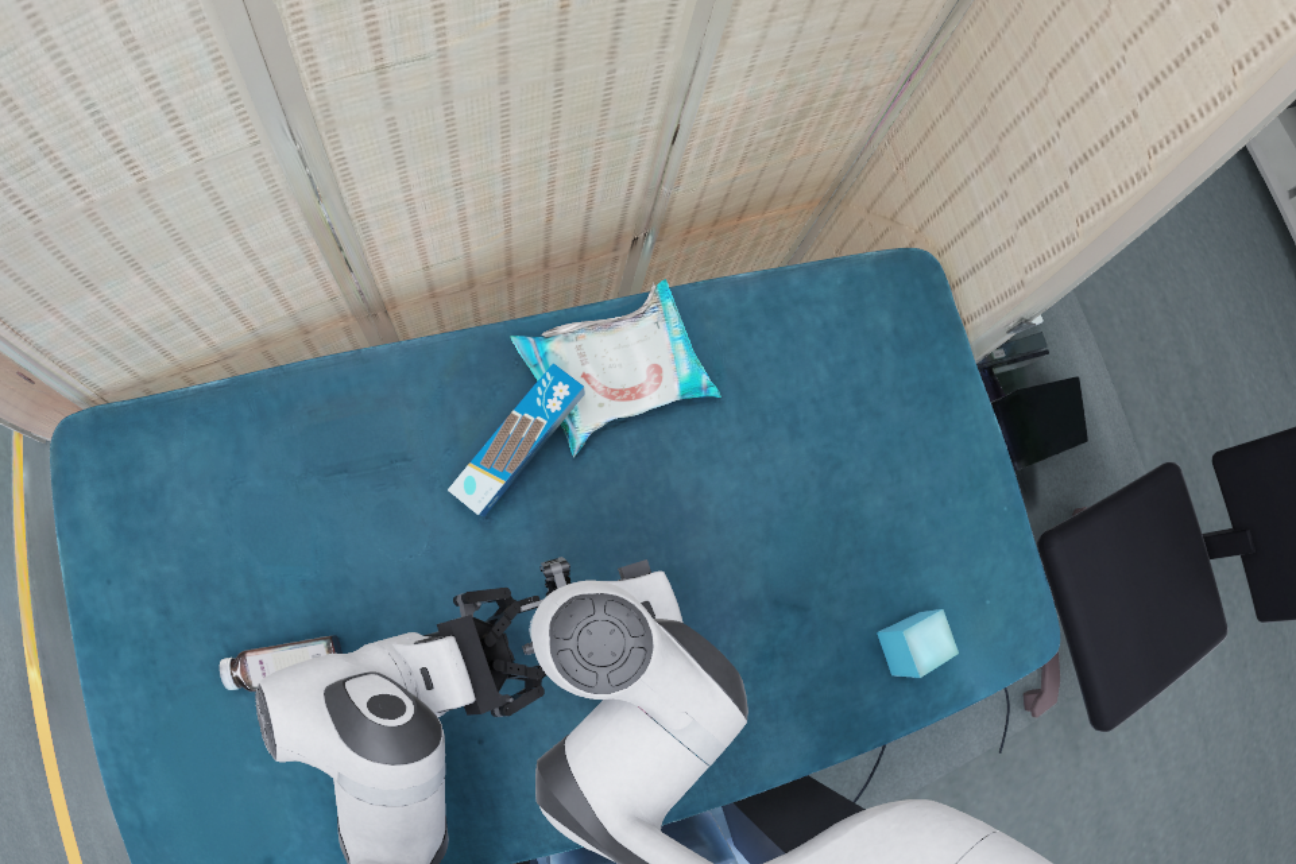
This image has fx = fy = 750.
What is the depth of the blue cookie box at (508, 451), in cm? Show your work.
Physical size ≈ 20.4 cm
Endpoints: (465, 504), (570, 376)
Size in the image = √((570 − 465)² + (504 − 376)²) = 166 px
Distance = focal length × physical size ÷ size in the image = 750 × 20.4 ÷ 166 = 92.2 cm
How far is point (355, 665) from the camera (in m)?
0.584
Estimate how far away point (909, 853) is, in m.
0.323
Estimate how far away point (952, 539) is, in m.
1.016
